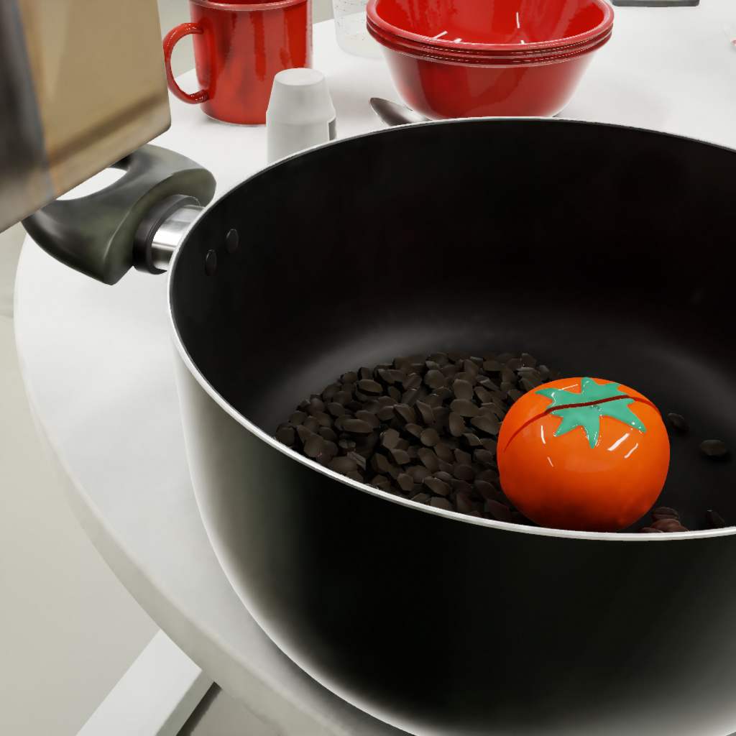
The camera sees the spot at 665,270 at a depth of 44.1 cm.
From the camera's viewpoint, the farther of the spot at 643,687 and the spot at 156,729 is the spot at 156,729.
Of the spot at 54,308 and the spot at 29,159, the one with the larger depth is the spot at 54,308.
